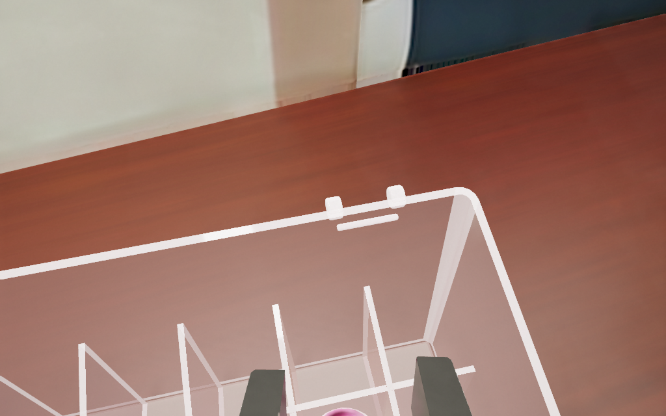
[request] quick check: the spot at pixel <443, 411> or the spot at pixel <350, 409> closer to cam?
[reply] the spot at pixel <443, 411>
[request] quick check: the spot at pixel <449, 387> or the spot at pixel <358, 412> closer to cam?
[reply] the spot at pixel <449, 387>
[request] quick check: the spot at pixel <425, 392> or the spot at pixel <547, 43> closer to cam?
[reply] the spot at pixel <425, 392>
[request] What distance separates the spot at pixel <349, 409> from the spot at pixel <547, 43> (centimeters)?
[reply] 30.8 centimeters
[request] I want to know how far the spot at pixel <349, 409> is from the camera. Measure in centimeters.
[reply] 11.6 centimeters
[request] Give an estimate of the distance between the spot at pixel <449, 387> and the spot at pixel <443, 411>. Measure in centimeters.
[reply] 0.6 centimeters
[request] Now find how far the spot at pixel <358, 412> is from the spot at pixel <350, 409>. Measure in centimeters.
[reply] 0.2 centimeters
